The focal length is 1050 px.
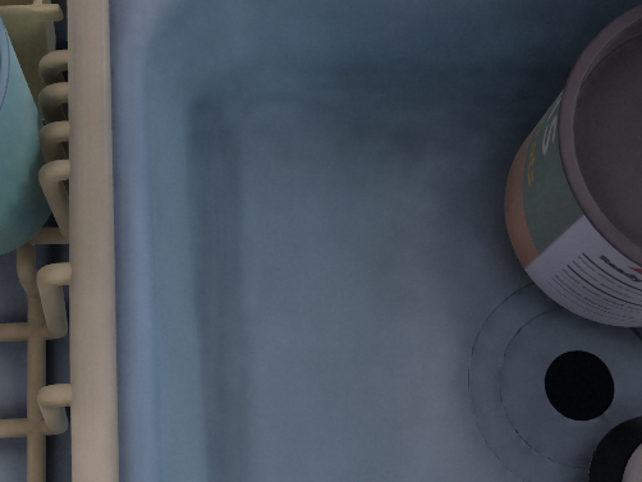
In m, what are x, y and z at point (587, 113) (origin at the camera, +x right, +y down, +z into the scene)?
(0.059, -0.028, 0.241)

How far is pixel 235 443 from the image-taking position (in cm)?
26.2

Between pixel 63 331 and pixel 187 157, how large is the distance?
5.4cm

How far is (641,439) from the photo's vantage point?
24.1 cm

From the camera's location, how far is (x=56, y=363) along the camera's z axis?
0.264 metres

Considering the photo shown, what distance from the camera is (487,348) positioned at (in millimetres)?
275

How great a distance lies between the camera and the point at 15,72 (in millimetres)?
195

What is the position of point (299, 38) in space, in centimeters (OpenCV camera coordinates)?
(-0.6, -5.0, 26.6)

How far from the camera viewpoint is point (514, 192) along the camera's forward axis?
0.893 feet

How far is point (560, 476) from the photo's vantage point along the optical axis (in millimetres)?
267

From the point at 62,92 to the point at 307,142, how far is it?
3.23 inches

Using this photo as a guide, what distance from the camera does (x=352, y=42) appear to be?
0.885ft

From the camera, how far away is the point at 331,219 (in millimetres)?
280

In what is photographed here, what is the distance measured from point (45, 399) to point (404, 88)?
132mm

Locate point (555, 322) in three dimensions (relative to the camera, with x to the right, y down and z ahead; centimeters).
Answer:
(6.1, 2.2, 27.9)
